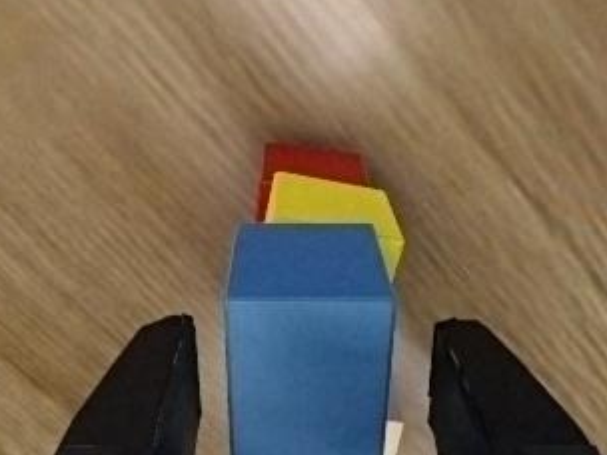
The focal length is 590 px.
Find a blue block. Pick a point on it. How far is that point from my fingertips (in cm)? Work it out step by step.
Where the fingertips would meet: at (314, 360), depth ≈ 13.1 cm
Blue block: at (278, 412), depth ≈ 11.1 cm
Ahead = object depth − fingertip depth = 11.1 − 13.1 = -2.0 cm
Right of the fingertips ≈ -0.7 cm
Down from the fingertips ≈ 0.3 cm
Total distance = √(ahead² + right² + down²) = √((-2.0)² + (-0.7)² + 0.3²) = 2.1 cm
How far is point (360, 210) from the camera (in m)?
0.142
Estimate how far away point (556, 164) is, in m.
0.190
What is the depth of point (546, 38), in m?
0.175
